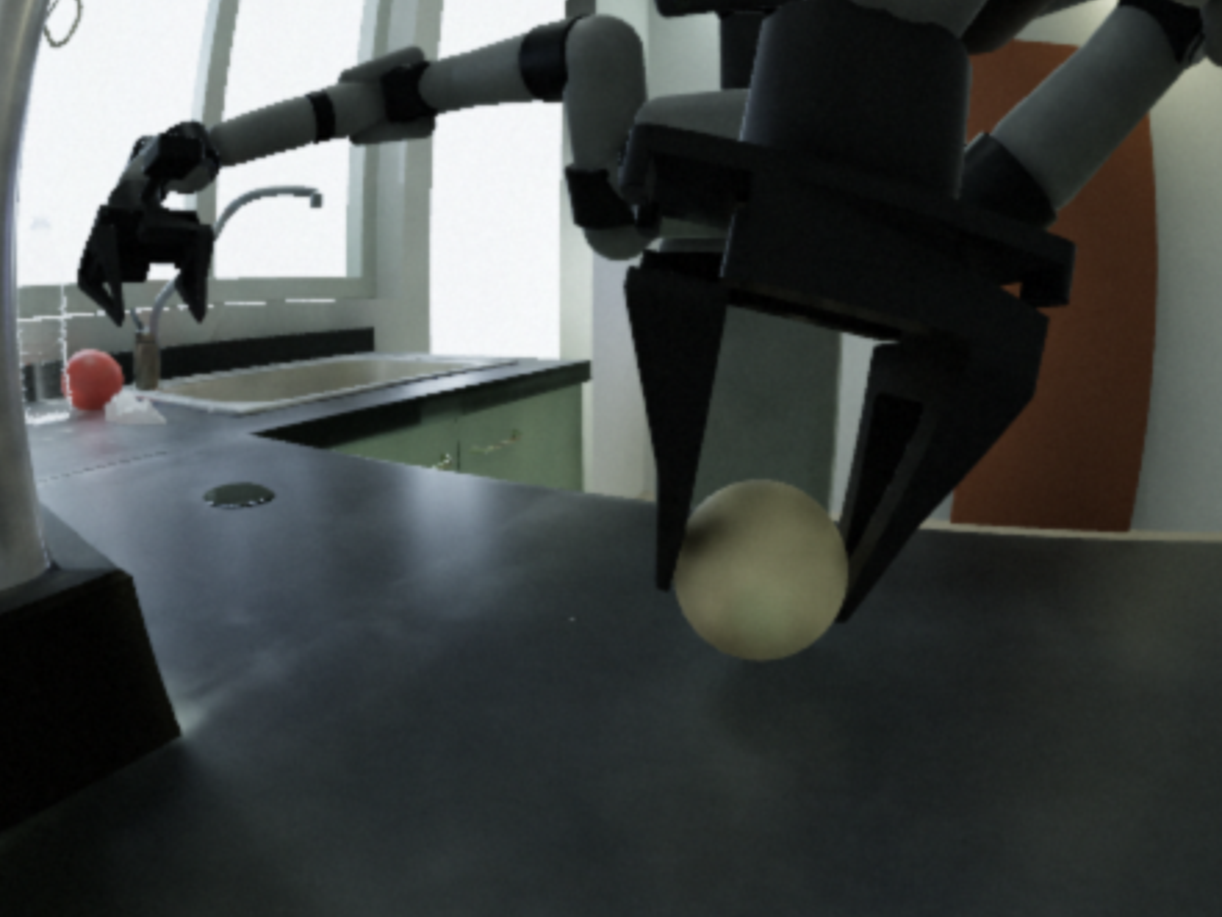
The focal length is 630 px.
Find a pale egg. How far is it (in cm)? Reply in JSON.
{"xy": [791, 583], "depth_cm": 12.7}
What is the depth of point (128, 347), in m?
0.74
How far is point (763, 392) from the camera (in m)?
0.54
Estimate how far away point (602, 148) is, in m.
0.56
